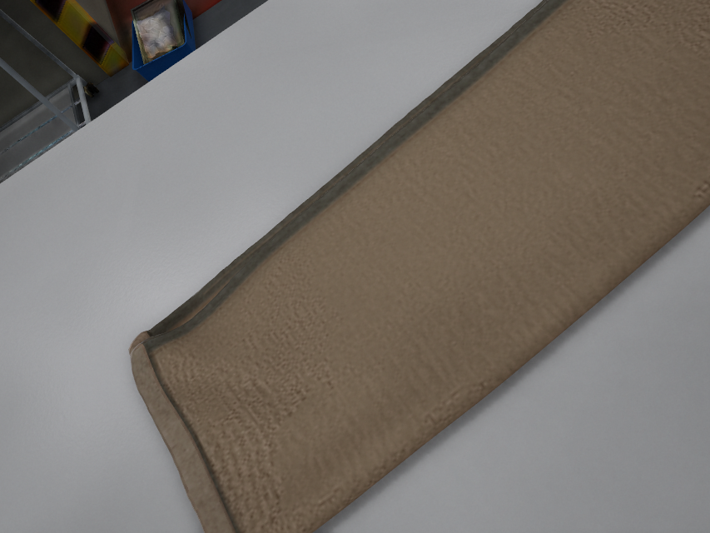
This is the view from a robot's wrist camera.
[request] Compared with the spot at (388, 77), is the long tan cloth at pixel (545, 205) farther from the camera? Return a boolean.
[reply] false
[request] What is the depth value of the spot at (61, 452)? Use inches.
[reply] about 13 in
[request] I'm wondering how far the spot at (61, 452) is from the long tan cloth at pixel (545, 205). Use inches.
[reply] about 13 in
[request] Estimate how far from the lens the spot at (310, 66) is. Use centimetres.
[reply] about 40 cm
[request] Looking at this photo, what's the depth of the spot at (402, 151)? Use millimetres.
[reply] about 333 mm
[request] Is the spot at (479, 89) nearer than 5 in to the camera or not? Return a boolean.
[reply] false
